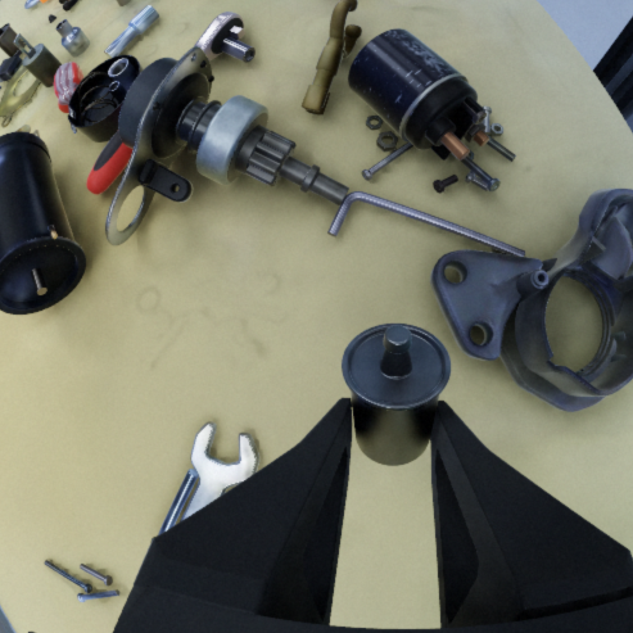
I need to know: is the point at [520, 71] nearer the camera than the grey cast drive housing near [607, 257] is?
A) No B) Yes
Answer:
A
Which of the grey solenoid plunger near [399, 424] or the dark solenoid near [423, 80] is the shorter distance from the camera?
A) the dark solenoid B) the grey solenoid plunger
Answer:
B
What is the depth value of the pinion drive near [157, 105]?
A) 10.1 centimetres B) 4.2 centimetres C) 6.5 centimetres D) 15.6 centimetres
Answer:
D
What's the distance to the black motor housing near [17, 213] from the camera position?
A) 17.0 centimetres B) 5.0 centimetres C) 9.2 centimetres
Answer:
A
